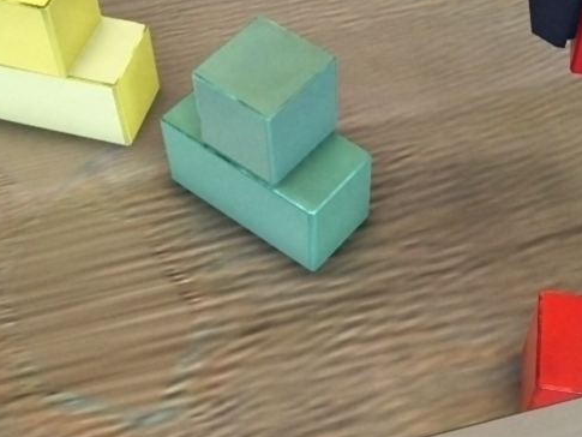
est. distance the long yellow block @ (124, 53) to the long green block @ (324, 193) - 8.6 centimeters.
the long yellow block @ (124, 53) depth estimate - 33.8 centimeters.
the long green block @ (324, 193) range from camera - 30.1 centimeters.
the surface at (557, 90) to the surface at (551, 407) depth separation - 20.8 centimeters.
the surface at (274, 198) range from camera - 30.5 centimeters.
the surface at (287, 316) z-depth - 31.1 centimeters.
